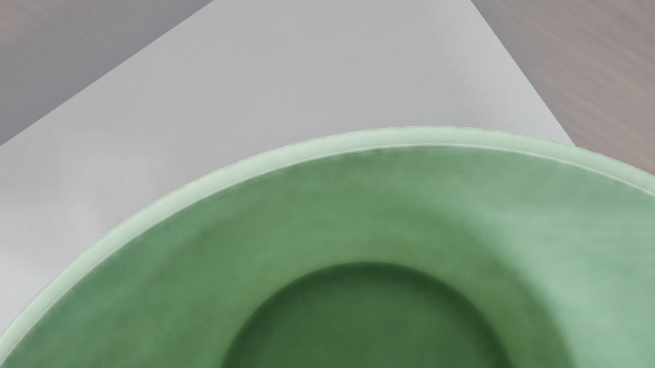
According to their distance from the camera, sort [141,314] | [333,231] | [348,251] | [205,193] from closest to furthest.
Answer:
[205,193]
[141,314]
[333,231]
[348,251]

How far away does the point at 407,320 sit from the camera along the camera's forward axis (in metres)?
0.134

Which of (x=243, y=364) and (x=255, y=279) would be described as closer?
(x=255, y=279)

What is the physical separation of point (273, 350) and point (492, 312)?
0.127 ft

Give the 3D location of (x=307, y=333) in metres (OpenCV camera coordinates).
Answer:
(-0.004, 0.027, 0.134)

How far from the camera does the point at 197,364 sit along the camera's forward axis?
0.114 metres

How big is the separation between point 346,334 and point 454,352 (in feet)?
0.064

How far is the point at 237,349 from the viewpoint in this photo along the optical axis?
0.434 feet

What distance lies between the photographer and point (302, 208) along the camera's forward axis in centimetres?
7.1

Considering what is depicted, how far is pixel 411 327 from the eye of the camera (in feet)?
0.440

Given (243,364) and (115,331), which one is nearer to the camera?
(115,331)

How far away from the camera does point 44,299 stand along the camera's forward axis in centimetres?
5.2

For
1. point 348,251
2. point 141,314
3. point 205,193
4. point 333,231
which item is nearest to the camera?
point 205,193

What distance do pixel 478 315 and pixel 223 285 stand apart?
5.6 centimetres

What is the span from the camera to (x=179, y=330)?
0.094 metres

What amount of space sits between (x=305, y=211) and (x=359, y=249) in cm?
4.4

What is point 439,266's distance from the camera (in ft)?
0.394

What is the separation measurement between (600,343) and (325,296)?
2.13 inches

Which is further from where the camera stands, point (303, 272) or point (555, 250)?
point (303, 272)

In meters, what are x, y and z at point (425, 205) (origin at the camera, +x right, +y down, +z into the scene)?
(0.010, 0.002, 0.078)

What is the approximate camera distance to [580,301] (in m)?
0.089

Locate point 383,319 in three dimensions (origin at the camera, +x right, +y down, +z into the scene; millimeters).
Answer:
(10, 24, 134)
